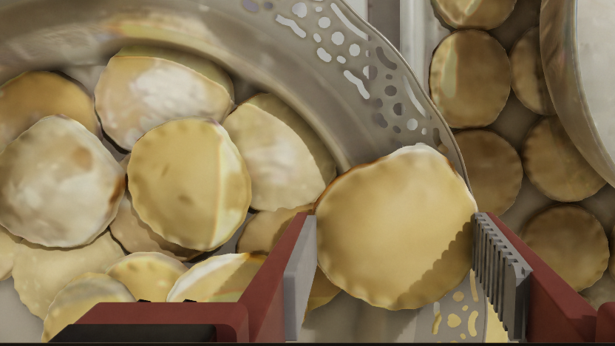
Operator: Suppose you drive the end effector forward by 0.37 inches. Would you still come up short of the silver serving dish at column 120, row 10? (yes/no)
Robot: Yes
Operator: how far ahead of the gripper tips is the floury yellow pastry at column 185, row 86 along its axis
Reply in plain English.
Robot: Depth-wise, along the approach, the floury yellow pastry at column 185, row 86 lies in front of the fingers by 1.3 inches.
Operator: From this vantage point, how far off is the floury pale pastry at column 53, row 189? Reply in plain English.
Robot: From the viewpoint of this photo, the floury pale pastry at column 53, row 189 is 6.2 inches away.
Operator: what's the side-to-side gap from the fingers to the floury pale pastry at column 53, row 189
Reply in plain English.
Robot: Measured left/right from the fingertips, the floury pale pastry at column 53, row 189 sits 5.2 inches to the left.
Operator: sideways offset the silver serving dish at column 120, row 10 vs gripper
Reply in plain English.
Robot: The horizontal offset in the image from the tool tip to the silver serving dish at column 120, row 10 is 4.0 inches to the left.
Operator: Would lining up on the floury yellow pastry at column 185, row 86 mean heading right? (yes/no)
Robot: No
Operator: On the wrist camera, does the arm need to shift up or down to be pointed dead at the floury yellow pastry at column 185, row 86? Reply in plain English.
Robot: In my own camera frame, to point at the floury yellow pastry at column 185, row 86 I have to go up.
